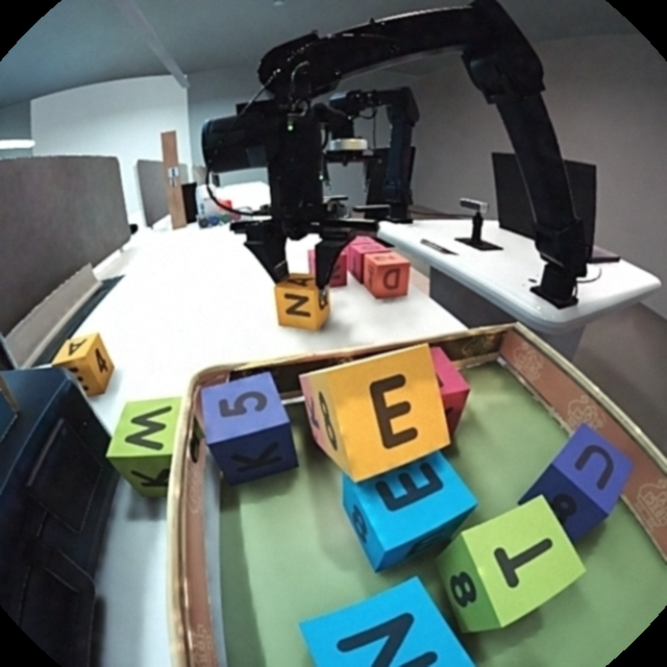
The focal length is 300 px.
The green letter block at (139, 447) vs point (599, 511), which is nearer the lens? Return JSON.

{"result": "point (599, 511)"}

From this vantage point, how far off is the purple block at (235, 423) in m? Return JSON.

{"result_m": 0.158}

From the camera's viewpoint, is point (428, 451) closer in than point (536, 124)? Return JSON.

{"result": true}

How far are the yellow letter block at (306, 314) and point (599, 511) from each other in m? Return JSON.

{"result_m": 0.310}

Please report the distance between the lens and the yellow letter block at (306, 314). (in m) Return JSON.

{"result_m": 0.324}

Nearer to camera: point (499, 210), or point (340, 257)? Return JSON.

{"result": "point (340, 257)"}

